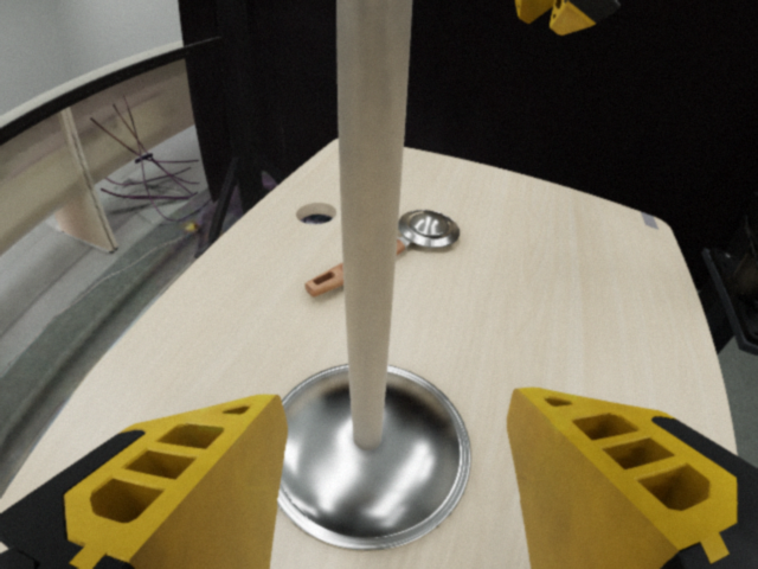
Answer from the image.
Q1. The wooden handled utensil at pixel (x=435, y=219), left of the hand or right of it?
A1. right

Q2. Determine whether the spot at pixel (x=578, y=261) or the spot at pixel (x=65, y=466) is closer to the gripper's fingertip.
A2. the spot at pixel (x=65, y=466)

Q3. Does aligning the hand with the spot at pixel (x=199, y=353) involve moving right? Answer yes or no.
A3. no

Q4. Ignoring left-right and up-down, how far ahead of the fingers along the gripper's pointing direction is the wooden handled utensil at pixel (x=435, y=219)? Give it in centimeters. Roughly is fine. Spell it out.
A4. thirty-five centimetres

